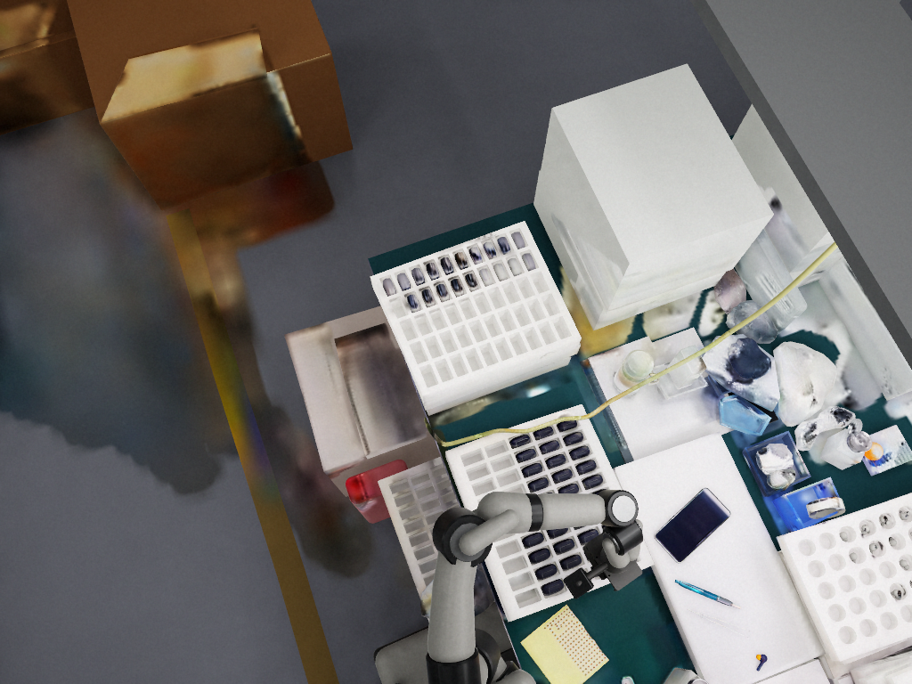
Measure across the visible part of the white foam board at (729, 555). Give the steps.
Real size: about 26.1 cm
Endpoints: (660, 586), (771, 538)
Apparent size = sqrt((771 - 660)^2 + (586 - 538)^2) = 121 px
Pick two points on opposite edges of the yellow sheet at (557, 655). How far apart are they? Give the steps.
Real size: about 12.5 cm
Endpoints: (540, 669), (588, 633)
Apparent size = sqrt((588 - 540)^2 + (669 - 633)^2) = 60 px
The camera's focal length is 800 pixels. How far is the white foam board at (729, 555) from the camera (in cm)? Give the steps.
Distance = focal length * real size / apparent size = 800 * 26.1 / 121 = 172.6 cm
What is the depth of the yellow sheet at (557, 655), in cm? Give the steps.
Distance = focal length * real size / apparent size = 800 * 12.5 / 60 = 166.7 cm
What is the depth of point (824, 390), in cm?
180.5
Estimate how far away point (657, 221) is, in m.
1.515
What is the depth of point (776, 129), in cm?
101.8
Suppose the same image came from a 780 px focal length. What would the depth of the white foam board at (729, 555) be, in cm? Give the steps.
Distance = focal length * real size / apparent size = 780 * 26.1 / 121 = 168.2 cm
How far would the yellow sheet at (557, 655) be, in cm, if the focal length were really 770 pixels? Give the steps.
Distance = focal length * real size / apparent size = 770 * 12.5 / 60 = 160.4 cm
